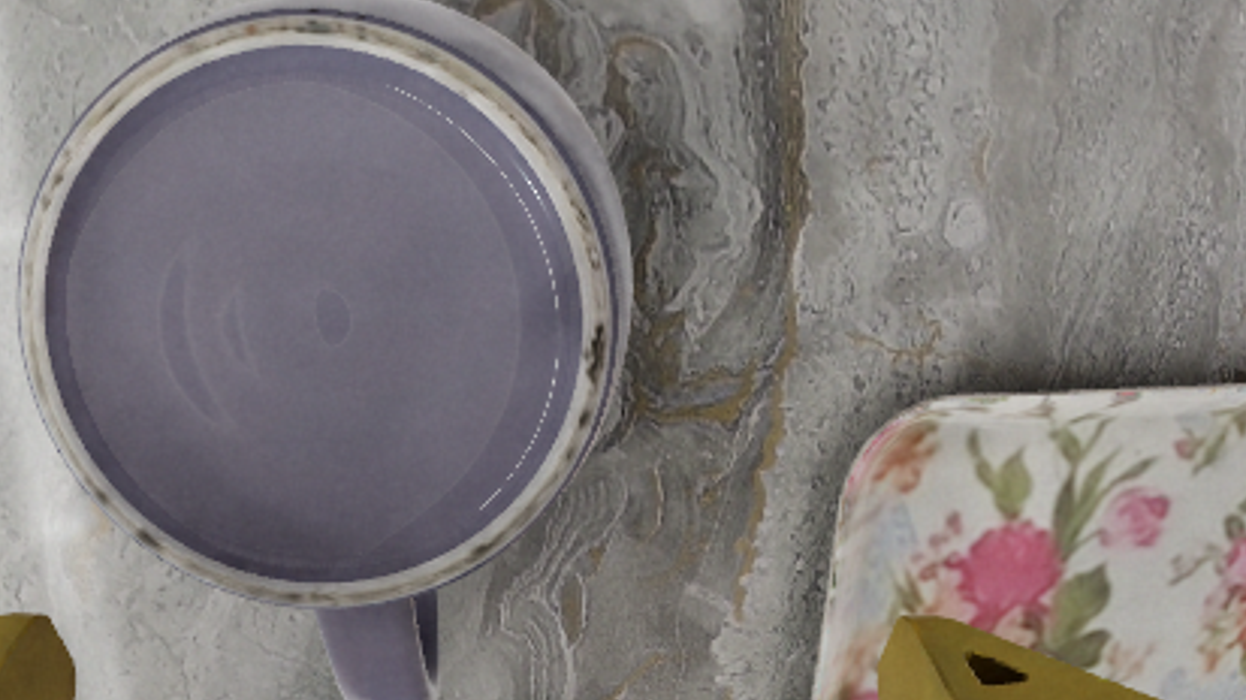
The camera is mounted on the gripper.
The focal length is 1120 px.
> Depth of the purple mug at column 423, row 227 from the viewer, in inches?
About 5.2 in
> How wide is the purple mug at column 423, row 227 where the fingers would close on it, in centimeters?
About 7.3 cm
